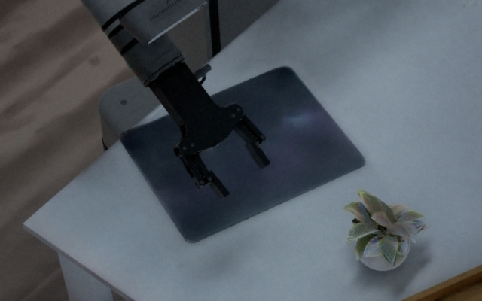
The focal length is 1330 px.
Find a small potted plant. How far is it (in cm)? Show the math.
Location: (392, 227)
Edges: (362, 262), (392, 204)
Apparent span = sqrt((392 - 362)^2 + (262 - 204)^2) = 65 px
True span: about 7.8 cm
Depth = focal length * true span / apparent span = 1330 * 7.8 / 65 = 159.6 cm
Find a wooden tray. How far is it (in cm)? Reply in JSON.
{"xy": [467, 279], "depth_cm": 155.9}
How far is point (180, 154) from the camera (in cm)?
146.5
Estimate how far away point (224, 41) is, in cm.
206.4
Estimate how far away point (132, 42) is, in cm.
145.5
